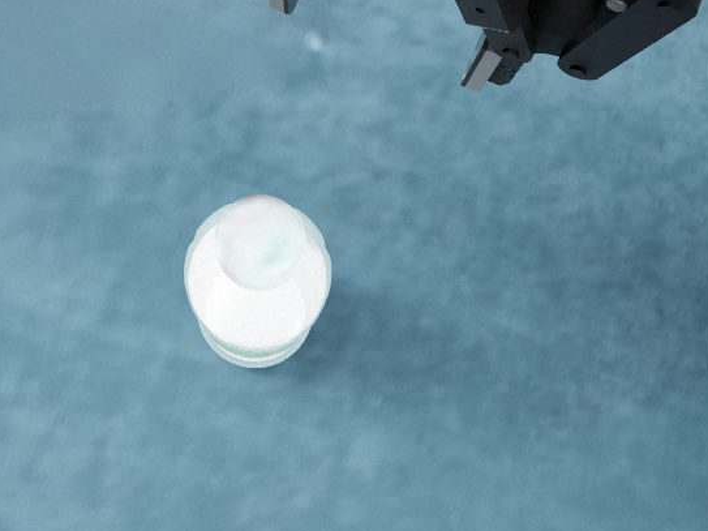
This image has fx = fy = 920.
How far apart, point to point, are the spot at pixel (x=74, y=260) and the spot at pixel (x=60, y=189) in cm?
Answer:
A straight line from the spot at pixel (x=74, y=260) to the spot at pixel (x=60, y=189) would be 4.3 centimeters long.
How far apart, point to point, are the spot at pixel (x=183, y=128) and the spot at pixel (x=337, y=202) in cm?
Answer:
A straight line from the spot at pixel (x=183, y=128) to the spot at pixel (x=337, y=202) would be 10.3 centimeters long.
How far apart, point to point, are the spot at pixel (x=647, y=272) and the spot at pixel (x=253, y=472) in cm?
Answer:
A straight line from the spot at pixel (x=647, y=272) to the spot at pixel (x=253, y=472) would be 26.4 centimeters long.
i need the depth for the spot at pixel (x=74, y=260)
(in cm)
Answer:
Seen from the camera, the spot at pixel (x=74, y=260) lies at a depth of 53.3 centimeters.
